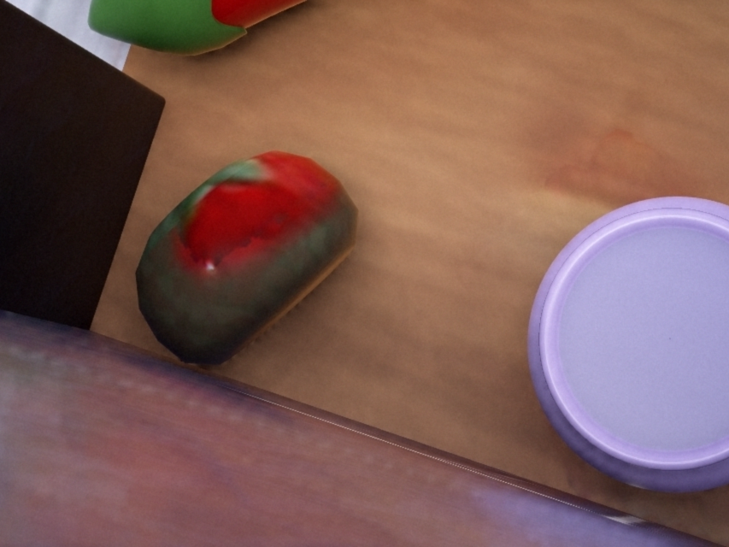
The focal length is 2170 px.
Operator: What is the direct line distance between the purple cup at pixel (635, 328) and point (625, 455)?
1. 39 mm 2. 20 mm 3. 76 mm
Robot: 2. 20 mm
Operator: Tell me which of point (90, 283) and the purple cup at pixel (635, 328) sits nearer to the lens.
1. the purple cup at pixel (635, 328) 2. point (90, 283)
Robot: 1. the purple cup at pixel (635, 328)
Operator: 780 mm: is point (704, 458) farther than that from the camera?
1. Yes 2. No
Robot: 2. No
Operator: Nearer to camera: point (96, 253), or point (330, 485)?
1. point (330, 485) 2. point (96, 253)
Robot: 1. point (330, 485)
